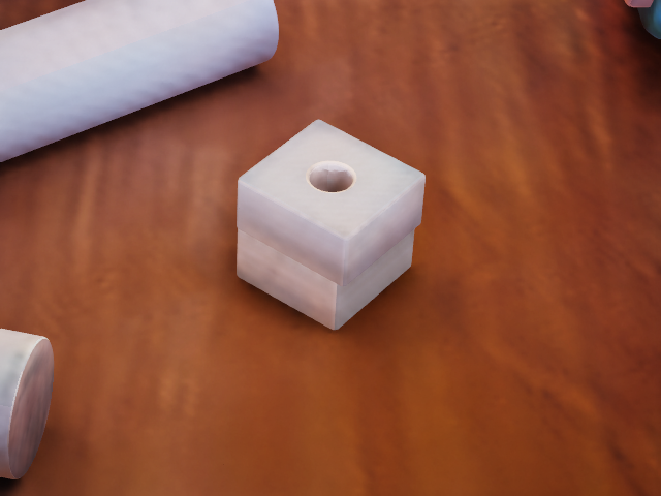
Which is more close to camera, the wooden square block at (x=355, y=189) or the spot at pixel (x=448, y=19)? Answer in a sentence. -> Between the wooden square block at (x=355, y=189) and the spot at pixel (x=448, y=19), the one that comes first in depth is the wooden square block at (x=355, y=189).
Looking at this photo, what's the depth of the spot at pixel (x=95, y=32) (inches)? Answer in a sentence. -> The spot at pixel (x=95, y=32) is at a depth of 21.7 in.
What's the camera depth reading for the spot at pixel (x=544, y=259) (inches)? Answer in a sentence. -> In camera coordinates, the spot at pixel (x=544, y=259) has a depth of 21.2 in.
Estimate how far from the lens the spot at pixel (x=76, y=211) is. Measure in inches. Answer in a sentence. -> The estimated depth of the spot at pixel (x=76, y=211) from the camera is 21.4 in.
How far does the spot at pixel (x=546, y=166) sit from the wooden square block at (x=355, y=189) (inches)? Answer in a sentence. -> The distance separating the wooden square block at (x=355, y=189) and the spot at pixel (x=546, y=166) is roughly 2.9 in.
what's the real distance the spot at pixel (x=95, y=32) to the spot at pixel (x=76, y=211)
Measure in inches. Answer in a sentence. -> The real-world distance between the spot at pixel (x=95, y=32) and the spot at pixel (x=76, y=211) is approximately 1.7 in.
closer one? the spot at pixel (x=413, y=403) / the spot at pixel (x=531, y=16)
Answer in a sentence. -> Of the spot at pixel (x=413, y=403) and the spot at pixel (x=531, y=16), nearest the camera position is the spot at pixel (x=413, y=403).
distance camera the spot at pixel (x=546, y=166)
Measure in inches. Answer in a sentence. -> The spot at pixel (x=546, y=166) lies at roughly 22.2 in from the camera.
